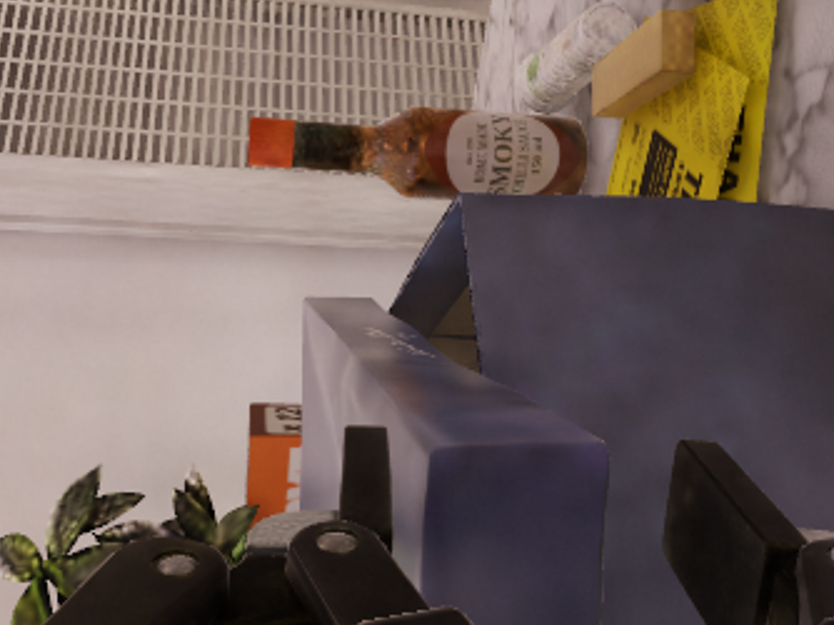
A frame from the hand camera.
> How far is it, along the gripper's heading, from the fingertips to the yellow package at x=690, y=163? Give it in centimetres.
about 22.7 cm
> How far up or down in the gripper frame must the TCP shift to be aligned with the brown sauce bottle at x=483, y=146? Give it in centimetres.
1.9 cm up
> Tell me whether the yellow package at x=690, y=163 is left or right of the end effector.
right
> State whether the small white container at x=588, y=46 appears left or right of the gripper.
right
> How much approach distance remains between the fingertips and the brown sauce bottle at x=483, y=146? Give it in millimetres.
about 347 mm
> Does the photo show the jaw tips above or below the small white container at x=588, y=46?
below
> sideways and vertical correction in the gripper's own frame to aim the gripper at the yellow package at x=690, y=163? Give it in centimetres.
10.5 cm right, 2.5 cm up
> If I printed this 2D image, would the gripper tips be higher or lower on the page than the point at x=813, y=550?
higher
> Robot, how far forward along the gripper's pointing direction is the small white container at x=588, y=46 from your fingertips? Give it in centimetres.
about 30.6 cm
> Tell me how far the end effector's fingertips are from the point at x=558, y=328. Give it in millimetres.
about 92 mm
